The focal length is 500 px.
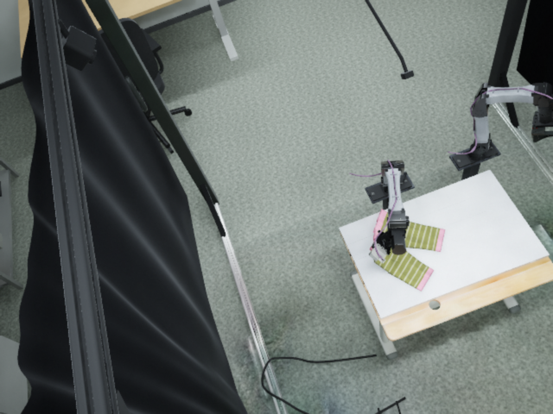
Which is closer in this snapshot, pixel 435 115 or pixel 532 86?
pixel 532 86

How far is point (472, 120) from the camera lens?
337.1 cm

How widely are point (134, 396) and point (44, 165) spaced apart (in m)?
0.602

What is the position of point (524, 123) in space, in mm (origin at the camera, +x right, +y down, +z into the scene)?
(1626, -548, 3281)

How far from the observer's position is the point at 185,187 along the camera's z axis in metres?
3.541

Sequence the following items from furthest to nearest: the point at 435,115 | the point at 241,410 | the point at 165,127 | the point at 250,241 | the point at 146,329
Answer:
the point at 435,115 > the point at 250,241 > the point at 165,127 > the point at 241,410 > the point at 146,329

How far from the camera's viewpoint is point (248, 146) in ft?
11.887

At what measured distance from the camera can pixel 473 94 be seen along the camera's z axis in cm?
347.9

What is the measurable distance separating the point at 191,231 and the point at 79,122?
1.661 m

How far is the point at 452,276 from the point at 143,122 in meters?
1.678

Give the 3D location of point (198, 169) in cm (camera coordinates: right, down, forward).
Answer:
(-47.6, -22.9, 303.7)

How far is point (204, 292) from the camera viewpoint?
2874mm

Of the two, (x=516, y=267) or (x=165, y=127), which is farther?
(x=165, y=127)

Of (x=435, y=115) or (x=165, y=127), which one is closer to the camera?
(x=165, y=127)

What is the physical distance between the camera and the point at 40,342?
89.3 centimetres

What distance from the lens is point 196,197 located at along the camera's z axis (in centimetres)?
347.7

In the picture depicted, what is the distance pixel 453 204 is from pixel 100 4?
1.803 m

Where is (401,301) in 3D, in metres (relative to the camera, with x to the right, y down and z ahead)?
(0.554, 0.420, 2.217)

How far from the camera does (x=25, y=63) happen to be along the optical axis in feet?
4.073

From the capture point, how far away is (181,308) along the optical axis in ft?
6.298

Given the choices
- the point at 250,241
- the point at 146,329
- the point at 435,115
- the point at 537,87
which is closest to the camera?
the point at 146,329

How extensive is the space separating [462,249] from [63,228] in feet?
6.155

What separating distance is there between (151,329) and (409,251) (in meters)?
1.320
